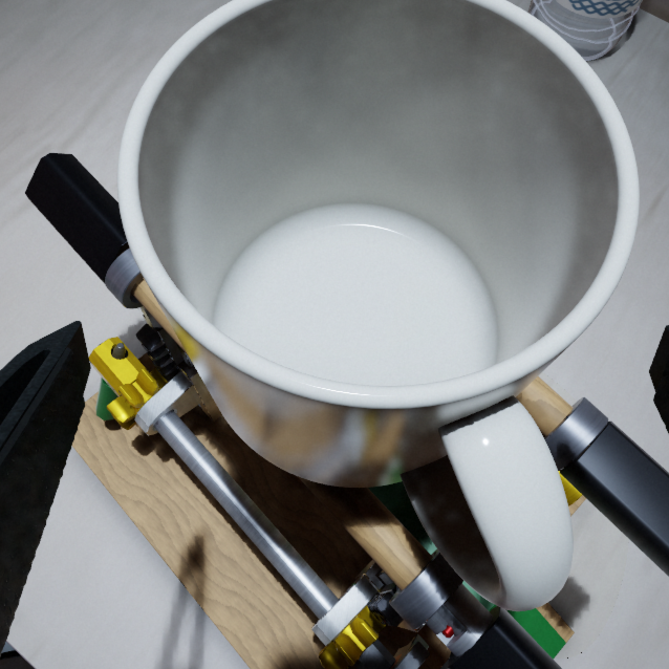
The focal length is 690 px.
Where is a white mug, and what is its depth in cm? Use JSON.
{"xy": [425, 241], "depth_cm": 21.1}
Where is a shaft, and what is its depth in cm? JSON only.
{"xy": [253, 524], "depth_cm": 26.6}
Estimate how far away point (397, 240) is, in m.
0.21
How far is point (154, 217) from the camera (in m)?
0.13
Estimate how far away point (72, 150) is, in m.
0.42
